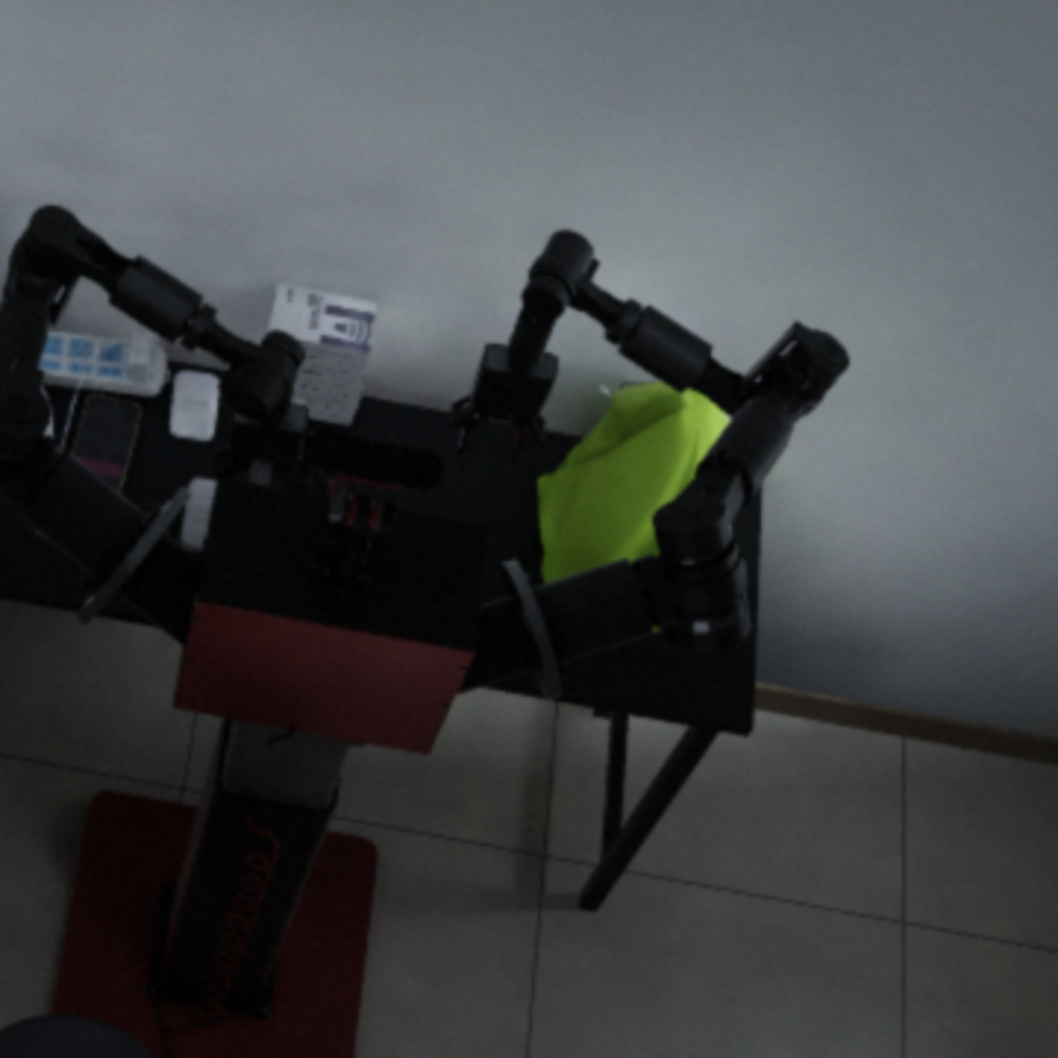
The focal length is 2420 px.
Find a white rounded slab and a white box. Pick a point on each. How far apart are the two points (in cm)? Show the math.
White rounded slab: at (195, 424), depth ≈ 341.3 cm
White box: at (310, 315), depth ≈ 331.1 cm
Gap in the image plane ≈ 21.3 cm
Depth gap = 341.3 - 331.1 = 10.2 cm
Distance = √(gap in the image plane² + depth gap²) = √(21.3² + 10.2²) = 23.6 cm
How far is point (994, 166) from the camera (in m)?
2.920
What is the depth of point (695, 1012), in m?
3.851
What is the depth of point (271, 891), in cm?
334.3
